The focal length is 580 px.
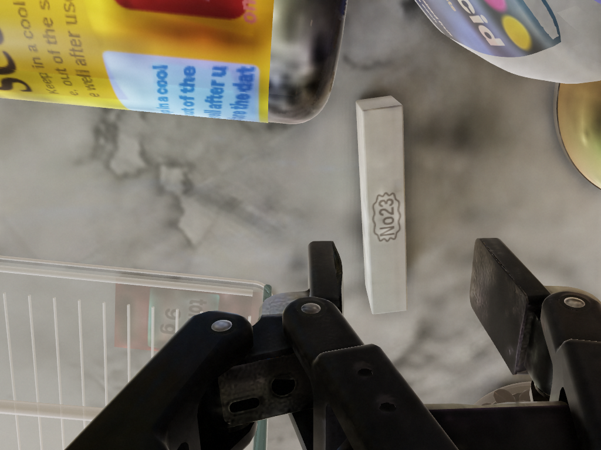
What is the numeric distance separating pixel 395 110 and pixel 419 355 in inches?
4.48

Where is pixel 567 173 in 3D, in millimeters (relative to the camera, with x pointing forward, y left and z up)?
(217, -100, 19)

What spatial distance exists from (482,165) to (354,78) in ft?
0.19

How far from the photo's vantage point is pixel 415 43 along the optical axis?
0.654ft

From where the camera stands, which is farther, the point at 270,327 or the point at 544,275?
the point at 544,275

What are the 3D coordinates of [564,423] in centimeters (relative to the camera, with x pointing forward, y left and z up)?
(9.2, -4.2, -3.1)

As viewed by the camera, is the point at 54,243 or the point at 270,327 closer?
the point at 270,327

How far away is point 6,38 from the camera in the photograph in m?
0.13

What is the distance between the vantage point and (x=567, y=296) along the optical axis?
124 millimetres

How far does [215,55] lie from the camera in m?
0.13

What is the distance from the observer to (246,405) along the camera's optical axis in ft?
0.39

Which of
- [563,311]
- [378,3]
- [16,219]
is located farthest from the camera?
[16,219]

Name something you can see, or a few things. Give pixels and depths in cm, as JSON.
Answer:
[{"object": "wooden block", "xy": [390, 218], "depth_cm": 19.5}]

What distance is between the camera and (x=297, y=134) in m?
0.21

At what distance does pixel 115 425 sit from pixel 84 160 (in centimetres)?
14.5

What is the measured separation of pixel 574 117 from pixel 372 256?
81 millimetres

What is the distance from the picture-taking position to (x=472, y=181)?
218mm

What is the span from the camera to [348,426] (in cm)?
8.6
